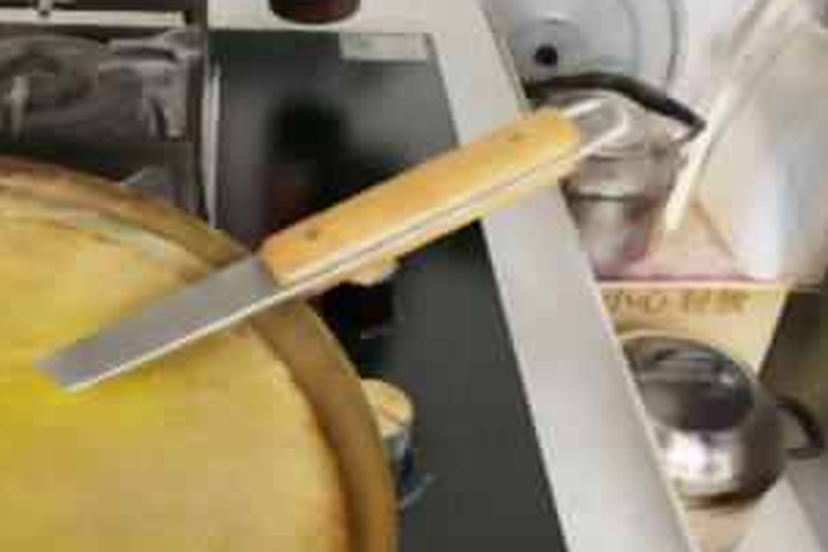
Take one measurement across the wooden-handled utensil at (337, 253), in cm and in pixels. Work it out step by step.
True span ~ 2.2 cm
Endpoints: (318, 213), (349, 278)
Span in the image = sqrt((349 - 318)**2 + (278 - 213)**2) = 72 px
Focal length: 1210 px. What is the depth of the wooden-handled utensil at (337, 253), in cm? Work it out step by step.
Depth = focal length * true span / span in the image = 1210 * 2.2 / 72 = 37.0 cm
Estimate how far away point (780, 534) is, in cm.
155.0
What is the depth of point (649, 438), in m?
0.57
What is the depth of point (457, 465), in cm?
54.5
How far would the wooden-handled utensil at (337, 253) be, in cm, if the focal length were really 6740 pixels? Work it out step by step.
Depth = focal length * true span / span in the image = 6740 * 2.2 / 72 = 205.9 cm
